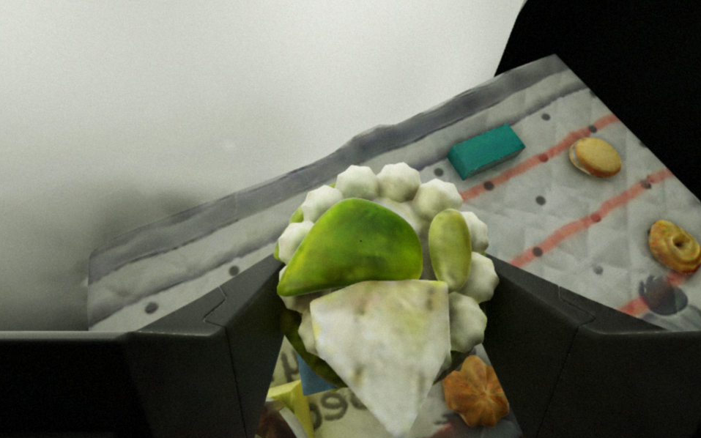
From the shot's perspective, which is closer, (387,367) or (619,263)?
(387,367)

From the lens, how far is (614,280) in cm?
25.2

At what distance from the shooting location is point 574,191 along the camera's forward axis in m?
0.280

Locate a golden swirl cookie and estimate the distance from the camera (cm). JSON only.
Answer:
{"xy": [678, 250], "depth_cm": 25.2}

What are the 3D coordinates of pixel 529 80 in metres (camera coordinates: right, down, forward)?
(0.184, -0.141, 0.326)

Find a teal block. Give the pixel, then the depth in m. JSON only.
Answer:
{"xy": [465, 160], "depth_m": 0.271}

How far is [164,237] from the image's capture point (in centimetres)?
25.6

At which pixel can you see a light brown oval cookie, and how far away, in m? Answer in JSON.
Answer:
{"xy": [606, 160], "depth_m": 0.282}

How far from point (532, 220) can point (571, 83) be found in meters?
0.169

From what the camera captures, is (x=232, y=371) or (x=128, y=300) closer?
(x=232, y=371)

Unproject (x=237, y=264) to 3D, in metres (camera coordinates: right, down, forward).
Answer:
(-0.089, 0.036, 0.249)

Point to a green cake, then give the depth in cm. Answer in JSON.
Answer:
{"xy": [384, 324], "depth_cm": 6.6}

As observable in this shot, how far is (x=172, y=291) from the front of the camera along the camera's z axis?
24.0 cm

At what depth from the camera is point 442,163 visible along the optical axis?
0.943 ft

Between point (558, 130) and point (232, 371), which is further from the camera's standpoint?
point (558, 130)

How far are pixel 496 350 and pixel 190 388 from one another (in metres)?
0.075

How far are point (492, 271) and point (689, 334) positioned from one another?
3.8 centimetres

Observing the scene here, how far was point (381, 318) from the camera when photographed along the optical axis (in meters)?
0.067

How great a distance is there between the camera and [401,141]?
0.295m

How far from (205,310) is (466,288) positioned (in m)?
0.059

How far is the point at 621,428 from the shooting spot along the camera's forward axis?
2.01 inches
